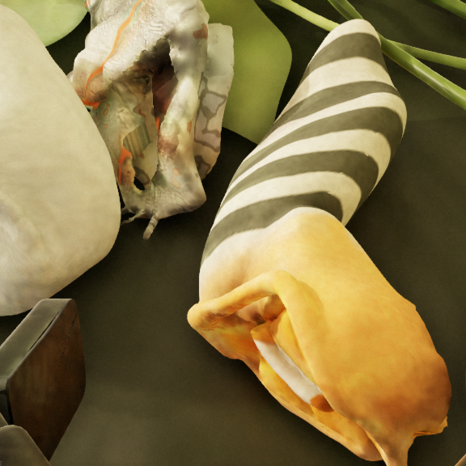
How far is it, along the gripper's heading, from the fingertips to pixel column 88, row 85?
6.4 cm more.

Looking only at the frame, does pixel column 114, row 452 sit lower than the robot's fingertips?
Yes.

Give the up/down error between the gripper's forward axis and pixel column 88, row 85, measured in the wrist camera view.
About 4.5 cm up.

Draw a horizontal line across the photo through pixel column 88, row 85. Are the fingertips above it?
No.

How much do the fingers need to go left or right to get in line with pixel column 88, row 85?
5.5 cm to the left or so.

